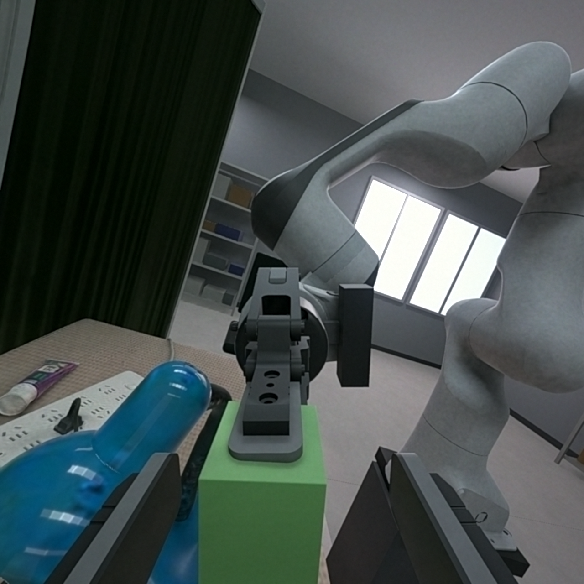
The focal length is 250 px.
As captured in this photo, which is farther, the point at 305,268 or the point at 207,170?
the point at 207,170

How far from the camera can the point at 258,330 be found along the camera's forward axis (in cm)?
11.1

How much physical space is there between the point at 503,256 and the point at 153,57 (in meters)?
0.873

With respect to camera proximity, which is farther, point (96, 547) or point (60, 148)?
point (60, 148)

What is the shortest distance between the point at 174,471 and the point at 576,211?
1.786 feet

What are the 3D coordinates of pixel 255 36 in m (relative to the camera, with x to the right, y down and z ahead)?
(-0.109, -0.769, 0.766)

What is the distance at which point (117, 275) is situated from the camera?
73.3cm

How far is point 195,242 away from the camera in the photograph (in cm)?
87.4

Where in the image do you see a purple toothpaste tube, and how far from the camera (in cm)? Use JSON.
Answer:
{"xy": [40, 376], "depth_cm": 42.4}

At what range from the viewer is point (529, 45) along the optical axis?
0.985ft

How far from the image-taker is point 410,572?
17.07 inches

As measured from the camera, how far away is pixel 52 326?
0.661 metres

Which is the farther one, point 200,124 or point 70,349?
point 200,124

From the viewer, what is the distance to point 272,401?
0.280 ft

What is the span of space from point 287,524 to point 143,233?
83.3 cm

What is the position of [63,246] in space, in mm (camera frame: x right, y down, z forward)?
(-555, -111, 620)

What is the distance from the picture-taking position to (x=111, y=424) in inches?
6.71

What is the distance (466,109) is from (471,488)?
1.789ft
